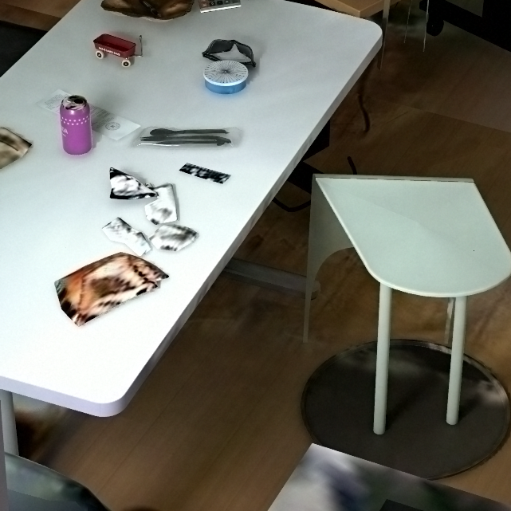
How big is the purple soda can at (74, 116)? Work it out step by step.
Real size: about 13.2 cm
Edges: (73, 94), (78, 155)
Size in pixels = sqrt((78 - 73)^2 + (155 - 94)^2) = 61 px
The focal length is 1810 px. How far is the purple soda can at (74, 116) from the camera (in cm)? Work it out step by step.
Depth = focal length * real size / size in pixels = 1810 * 13.2 / 61 = 391.7 cm
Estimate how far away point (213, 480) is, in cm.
418.2
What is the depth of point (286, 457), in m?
4.246
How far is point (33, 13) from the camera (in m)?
5.946
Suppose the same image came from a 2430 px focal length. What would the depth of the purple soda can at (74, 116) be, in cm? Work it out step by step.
Depth = focal length * real size / size in pixels = 2430 * 13.2 / 61 = 525.8 cm
